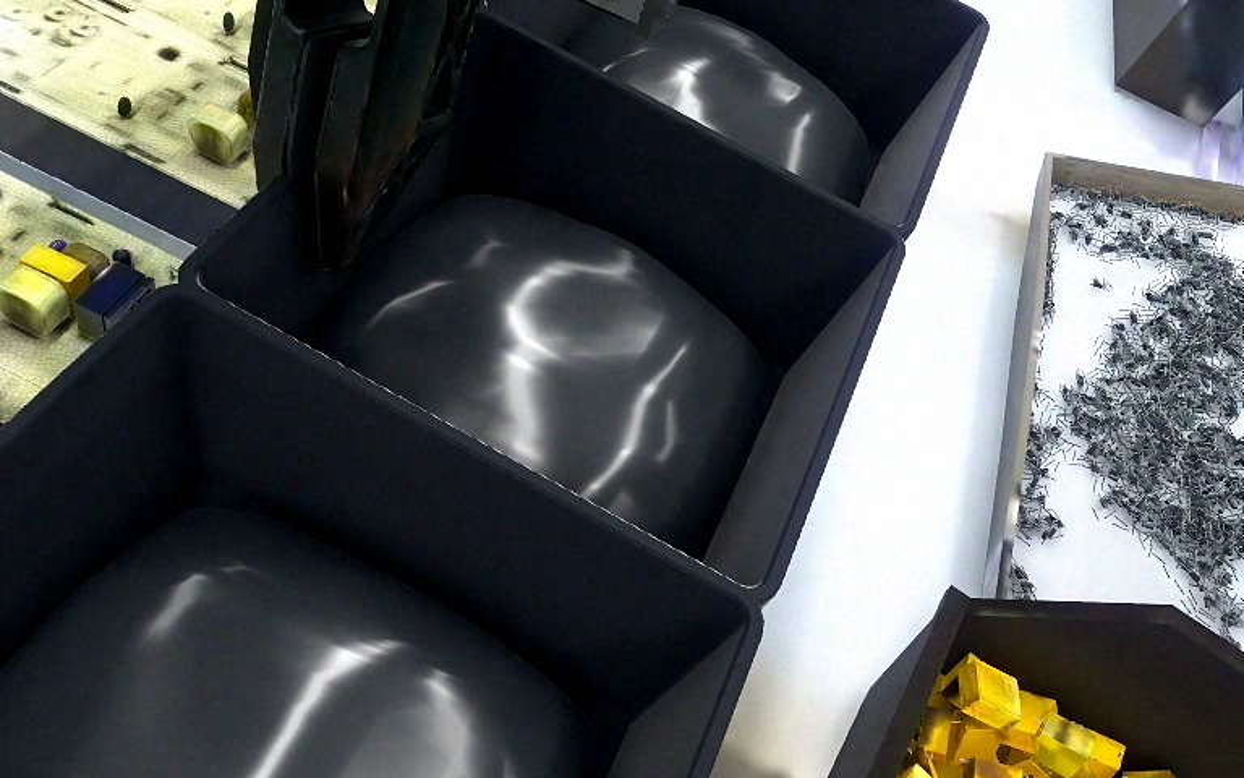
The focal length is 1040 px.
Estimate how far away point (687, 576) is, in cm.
18.4
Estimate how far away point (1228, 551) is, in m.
0.447
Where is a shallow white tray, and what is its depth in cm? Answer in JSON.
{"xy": [1095, 568], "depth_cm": 44.5}
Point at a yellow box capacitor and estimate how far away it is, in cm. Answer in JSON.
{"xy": [987, 697], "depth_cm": 33.3}
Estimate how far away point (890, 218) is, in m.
0.277
